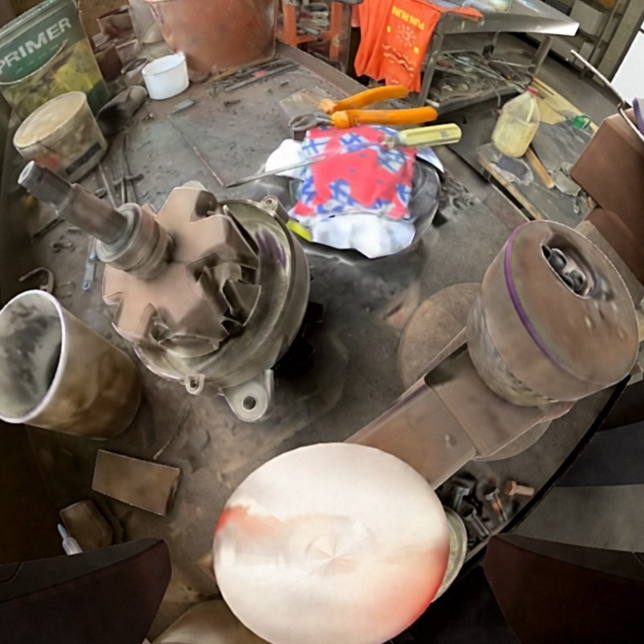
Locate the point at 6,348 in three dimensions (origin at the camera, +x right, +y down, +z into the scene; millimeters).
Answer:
(-227, 16, 178)

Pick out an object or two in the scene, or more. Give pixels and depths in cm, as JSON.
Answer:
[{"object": "orange handled pliers", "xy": [344, 120], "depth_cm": 29.8}, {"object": "round drum", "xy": [539, 328], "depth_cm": 8.9}, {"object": "alternator rotor", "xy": [190, 282], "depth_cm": 16.8}, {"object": "open metal can", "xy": [41, 358], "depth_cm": 21.5}]

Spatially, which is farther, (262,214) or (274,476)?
(262,214)

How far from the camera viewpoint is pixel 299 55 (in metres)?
0.442

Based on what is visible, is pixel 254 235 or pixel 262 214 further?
pixel 254 235

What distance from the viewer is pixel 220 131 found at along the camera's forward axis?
15.00 inches

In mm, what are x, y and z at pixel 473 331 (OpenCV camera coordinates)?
(59, 3, 127)

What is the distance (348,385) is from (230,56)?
50.0cm

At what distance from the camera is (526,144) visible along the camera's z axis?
114.2cm

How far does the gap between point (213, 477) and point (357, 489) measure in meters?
0.195

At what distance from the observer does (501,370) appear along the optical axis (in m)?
0.113

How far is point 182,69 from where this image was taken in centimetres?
40.1

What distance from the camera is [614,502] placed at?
2.993ft

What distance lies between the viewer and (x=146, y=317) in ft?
0.579

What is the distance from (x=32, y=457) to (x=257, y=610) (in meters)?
0.418

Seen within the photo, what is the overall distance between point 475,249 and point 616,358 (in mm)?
244

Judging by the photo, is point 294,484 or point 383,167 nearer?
point 294,484

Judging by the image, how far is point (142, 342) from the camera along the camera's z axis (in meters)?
0.178
